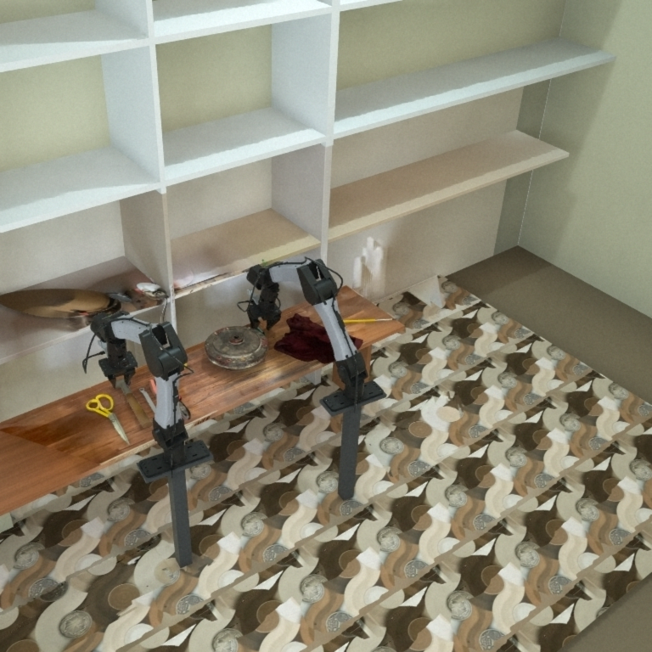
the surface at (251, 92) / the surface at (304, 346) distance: 3.0 feet
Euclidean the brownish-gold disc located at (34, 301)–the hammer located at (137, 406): 1.6 feet
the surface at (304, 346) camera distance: 9.7 feet
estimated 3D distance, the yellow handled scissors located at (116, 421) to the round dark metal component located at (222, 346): 1.4 feet
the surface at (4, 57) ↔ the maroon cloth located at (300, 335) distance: 4.4 feet
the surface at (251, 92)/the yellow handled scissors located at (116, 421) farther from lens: the surface at (251, 92)
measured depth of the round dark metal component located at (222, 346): 9.2 feet
